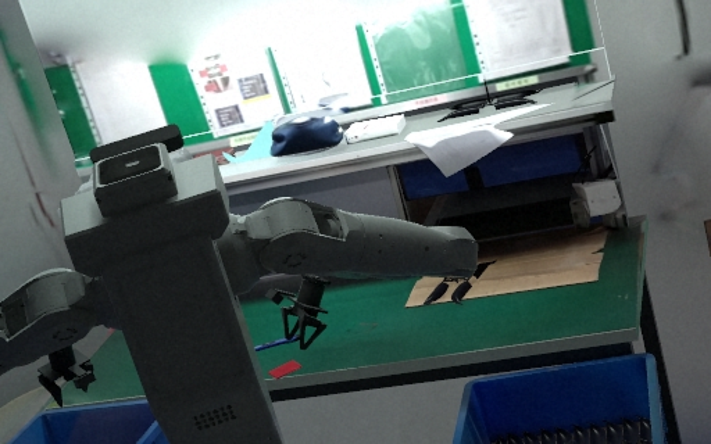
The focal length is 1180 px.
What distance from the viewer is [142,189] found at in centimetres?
190.1

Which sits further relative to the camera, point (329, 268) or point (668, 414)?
point (668, 414)

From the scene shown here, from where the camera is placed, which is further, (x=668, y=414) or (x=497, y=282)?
(x=668, y=414)

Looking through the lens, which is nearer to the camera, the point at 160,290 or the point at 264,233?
the point at 160,290

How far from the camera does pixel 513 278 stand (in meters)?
2.953

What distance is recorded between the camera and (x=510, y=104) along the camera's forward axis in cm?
293.7

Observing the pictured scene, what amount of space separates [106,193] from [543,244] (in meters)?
1.513

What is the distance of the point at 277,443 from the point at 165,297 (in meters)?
0.421

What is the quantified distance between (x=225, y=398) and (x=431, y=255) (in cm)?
53.8

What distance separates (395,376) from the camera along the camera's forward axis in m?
2.726

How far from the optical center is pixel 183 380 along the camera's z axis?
1.971 m

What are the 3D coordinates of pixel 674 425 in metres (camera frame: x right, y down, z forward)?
(0.877, 0.560, 3.254)

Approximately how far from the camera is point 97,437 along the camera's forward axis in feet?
9.625

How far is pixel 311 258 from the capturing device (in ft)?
7.122

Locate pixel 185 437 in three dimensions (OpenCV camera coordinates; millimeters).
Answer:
(-297, 377, 2066)

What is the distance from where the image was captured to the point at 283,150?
3027mm

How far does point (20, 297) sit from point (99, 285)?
0.630 ft
